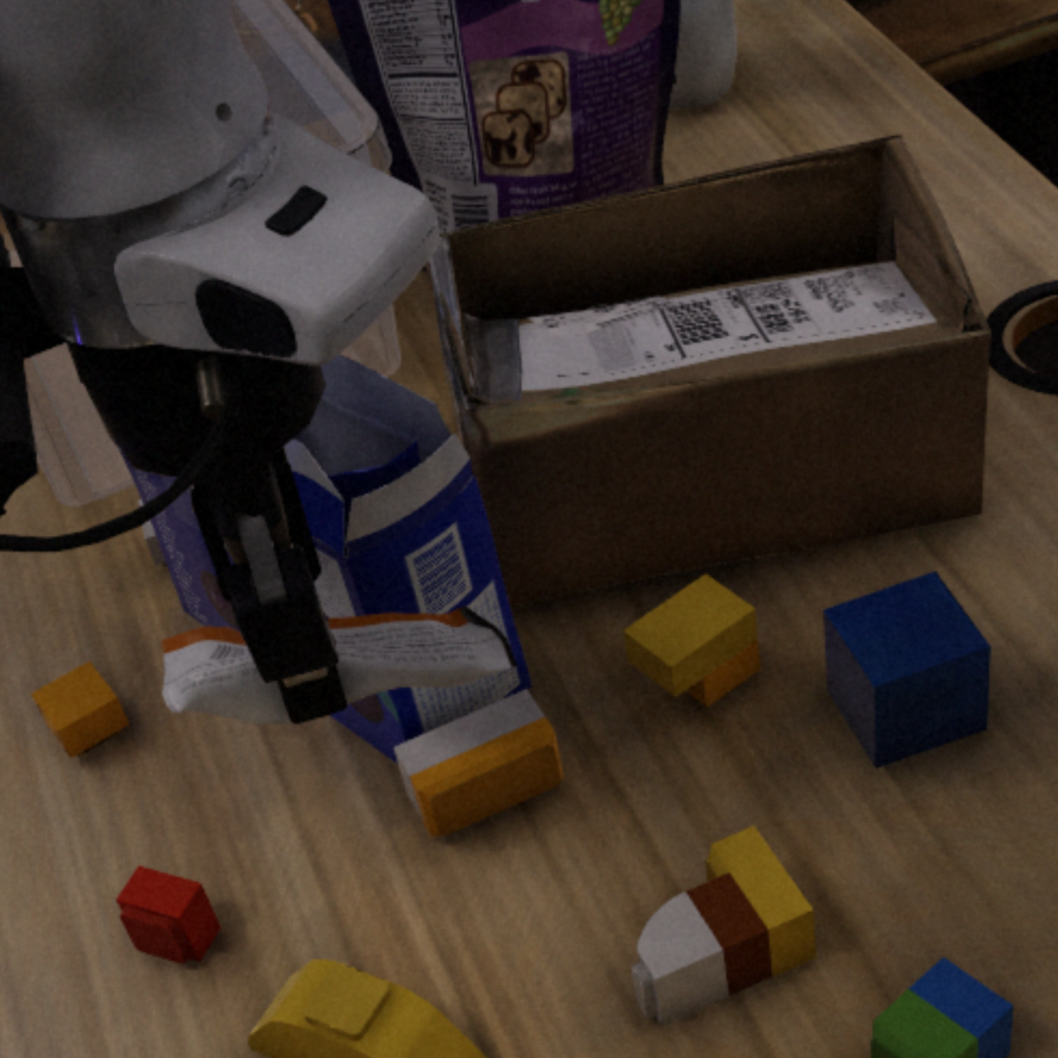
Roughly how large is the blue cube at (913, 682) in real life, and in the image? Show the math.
Physical size ≈ 7.0 cm
Edges: (881, 590), (936, 747)
Size in pixels = √((936 − 881)² + (747 − 590)²) = 166 px
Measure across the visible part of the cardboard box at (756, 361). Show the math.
Physical size ≈ 23.2 cm
Edges: (457, 423), (984, 315)
Size in pixels = √((984 − 457)² + (423 − 315)²) = 538 px
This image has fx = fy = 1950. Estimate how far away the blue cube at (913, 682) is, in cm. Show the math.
Depth = focal length × physical size ÷ size in pixels = 1950 × 7.0 ÷ 166 = 82.2 cm
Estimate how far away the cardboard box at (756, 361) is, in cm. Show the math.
Depth = focal length × physical size ÷ size in pixels = 1950 × 23.2 ÷ 538 = 84.1 cm
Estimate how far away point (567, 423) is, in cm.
85.8
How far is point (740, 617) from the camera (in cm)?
83.9
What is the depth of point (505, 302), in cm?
98.5
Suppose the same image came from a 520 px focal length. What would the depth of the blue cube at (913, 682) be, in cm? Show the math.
Depth = focal length × physical size ÷ size in pixels = 520 × 7.0 ÷ 166 = 21.9 cm
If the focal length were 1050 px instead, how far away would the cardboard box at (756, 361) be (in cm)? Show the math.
Depth = focal length × physical size ÷ size in pixels = 1050 × 23.2 ÷ 538 = 45.3 cm
